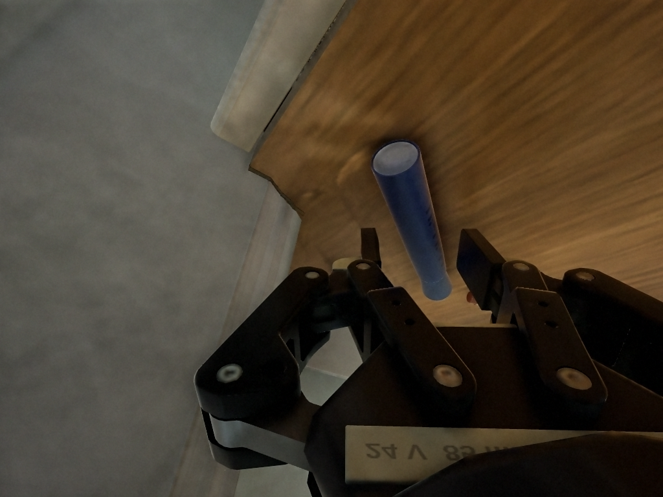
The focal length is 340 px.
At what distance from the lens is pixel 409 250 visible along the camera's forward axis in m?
0.17

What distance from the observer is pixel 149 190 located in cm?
13.2

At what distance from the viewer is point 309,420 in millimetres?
77

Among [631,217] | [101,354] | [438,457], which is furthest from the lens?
[631,217]

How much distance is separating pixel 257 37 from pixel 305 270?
79 millimetres

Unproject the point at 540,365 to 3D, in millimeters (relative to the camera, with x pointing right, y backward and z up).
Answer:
(45, -74, -25)

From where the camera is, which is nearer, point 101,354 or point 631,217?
point 101,354

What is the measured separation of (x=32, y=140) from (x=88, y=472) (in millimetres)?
107

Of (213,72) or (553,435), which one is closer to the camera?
(553,435)

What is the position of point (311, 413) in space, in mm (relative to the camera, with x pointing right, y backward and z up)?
(-5, -78, -38)

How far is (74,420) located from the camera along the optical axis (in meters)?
0.10

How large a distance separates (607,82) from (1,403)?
192 millimetres

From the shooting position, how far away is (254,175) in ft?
0.53

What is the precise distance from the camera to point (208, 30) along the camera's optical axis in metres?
0.17

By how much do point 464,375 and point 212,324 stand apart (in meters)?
0.09

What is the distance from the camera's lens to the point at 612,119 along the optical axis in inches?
4.38

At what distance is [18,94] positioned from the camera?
11.9 centimetres
